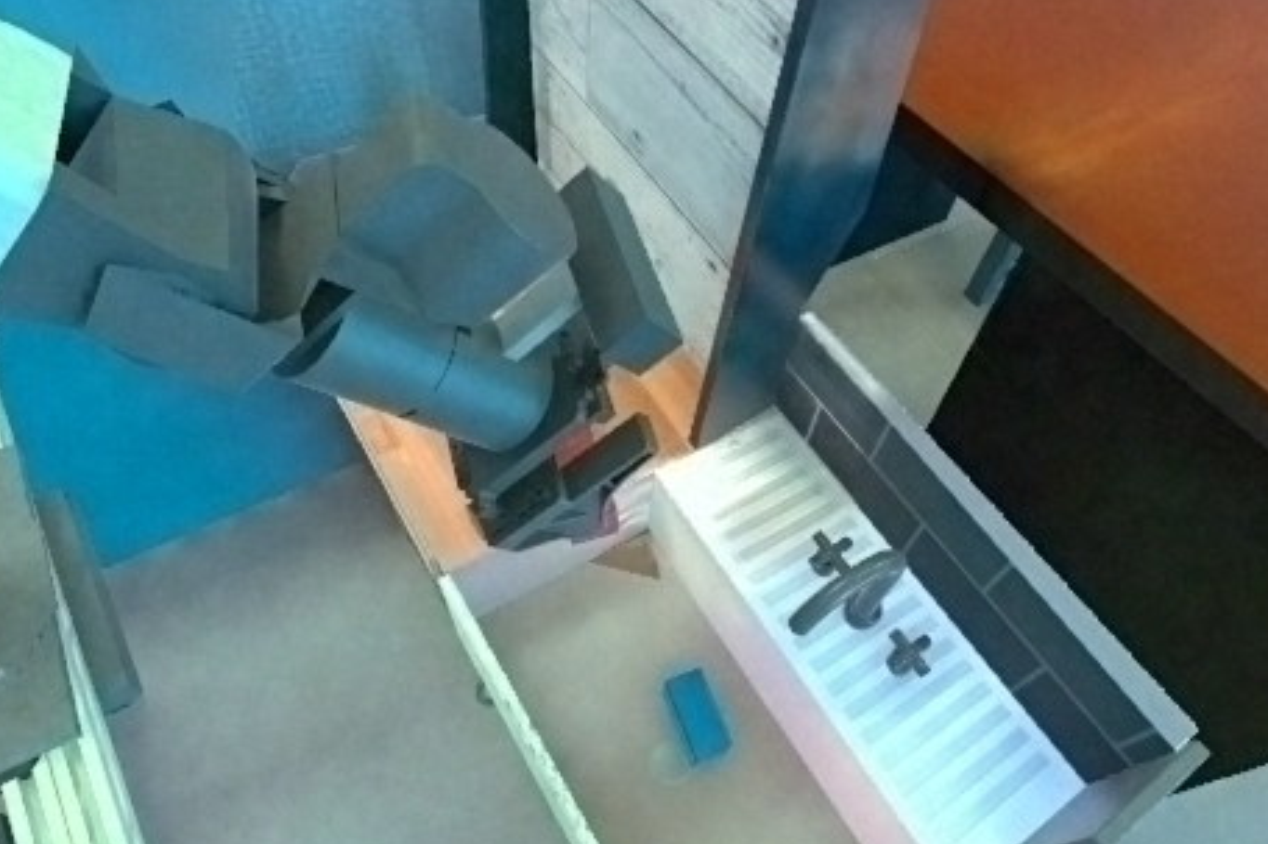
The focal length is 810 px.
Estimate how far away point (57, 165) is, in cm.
21.6
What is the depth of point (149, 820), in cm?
90.3
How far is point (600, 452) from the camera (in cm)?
38.0
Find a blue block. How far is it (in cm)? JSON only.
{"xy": [712, 745], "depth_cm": 56.1}
